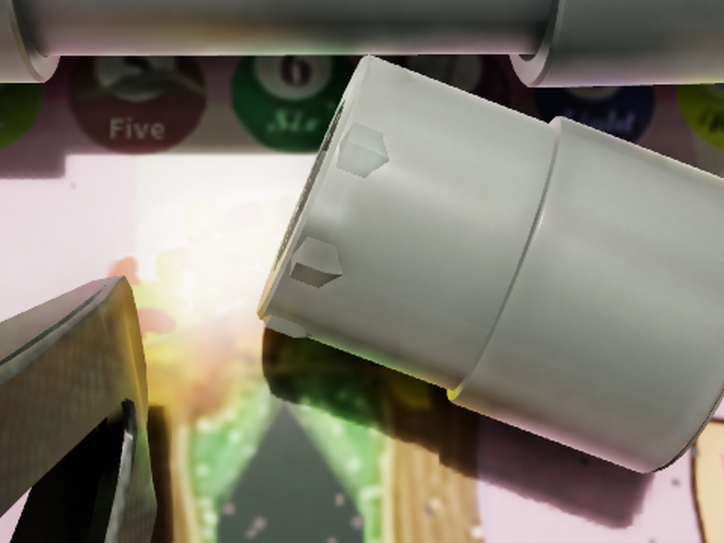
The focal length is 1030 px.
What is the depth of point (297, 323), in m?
0.105
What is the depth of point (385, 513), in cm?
11.9
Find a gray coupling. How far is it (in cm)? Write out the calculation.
Location: (456, 201)
Opposite edges: (469, 409), (579, 123)
Size in pixels = √((579 - 469)² + (409 - 123)²) = 306 px
Actual size ≈ 3.1 cm
Distance from the camera = focal length × actual size / size in pixels = 1030 × 3.1 / 306 = 10.4 cm
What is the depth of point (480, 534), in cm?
12.0
